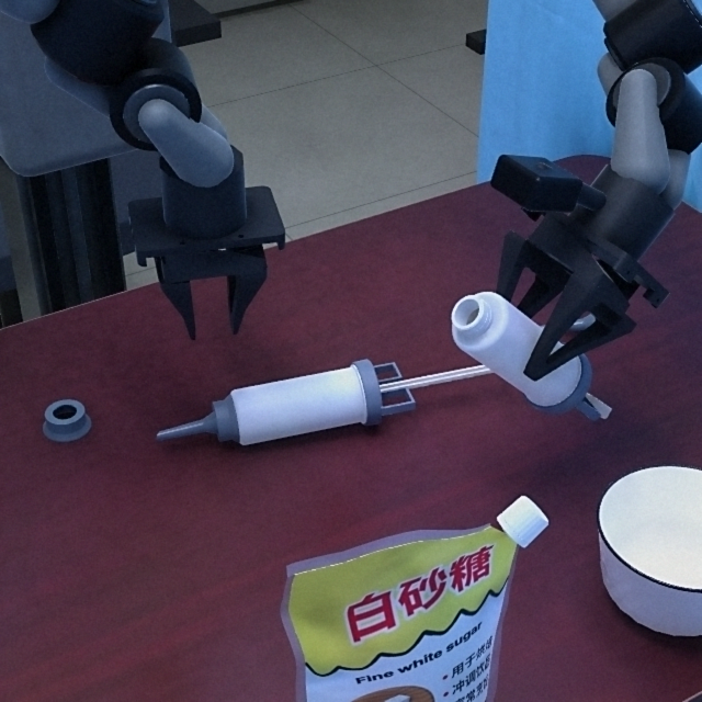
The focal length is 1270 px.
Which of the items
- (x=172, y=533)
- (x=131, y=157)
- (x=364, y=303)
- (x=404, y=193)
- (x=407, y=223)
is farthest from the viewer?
(x=404, y=193)

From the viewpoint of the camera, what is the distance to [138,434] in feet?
3.28

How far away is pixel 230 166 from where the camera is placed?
83.0 cm

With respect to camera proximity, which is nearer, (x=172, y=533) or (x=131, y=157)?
(x=172, y=533)

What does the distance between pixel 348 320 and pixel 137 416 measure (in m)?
0.21

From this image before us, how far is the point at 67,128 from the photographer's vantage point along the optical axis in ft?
3.75

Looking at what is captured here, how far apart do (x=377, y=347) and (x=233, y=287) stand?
20.0cm

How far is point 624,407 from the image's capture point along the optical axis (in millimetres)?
1028

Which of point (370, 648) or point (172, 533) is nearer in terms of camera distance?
point (370, 648)

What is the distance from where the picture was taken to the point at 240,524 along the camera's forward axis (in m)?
0.92

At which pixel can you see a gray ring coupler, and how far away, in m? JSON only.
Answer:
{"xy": [60, 428], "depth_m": 0.988}

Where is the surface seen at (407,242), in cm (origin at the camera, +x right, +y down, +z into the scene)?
(5.5, -10.5, 122.8)

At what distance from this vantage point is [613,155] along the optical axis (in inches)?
33.23

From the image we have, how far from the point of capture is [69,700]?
0.80m

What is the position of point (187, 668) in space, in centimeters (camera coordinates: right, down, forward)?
(-10.6, 20.4, 81.5)

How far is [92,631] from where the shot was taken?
840mm

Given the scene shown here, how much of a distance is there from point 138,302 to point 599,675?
0.55 meters

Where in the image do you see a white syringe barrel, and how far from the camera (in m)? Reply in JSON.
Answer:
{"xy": [496, 332], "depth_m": 0.820}

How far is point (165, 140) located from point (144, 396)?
0.31 metres
